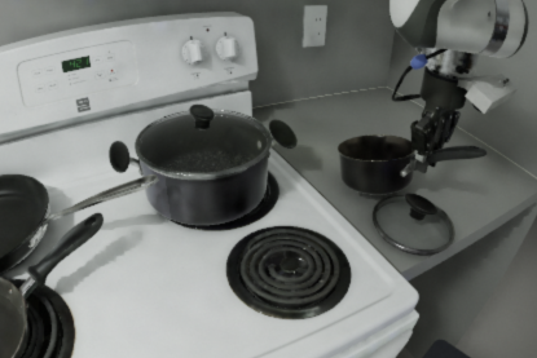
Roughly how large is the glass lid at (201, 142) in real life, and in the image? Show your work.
Real size ≈ 22.7 cm
Edges: (134, 142), (271, 142)
Apparent size = 271 − 134 = 137 px
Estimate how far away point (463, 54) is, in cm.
45.5
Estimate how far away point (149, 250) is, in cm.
60.2
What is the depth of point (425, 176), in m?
0.762
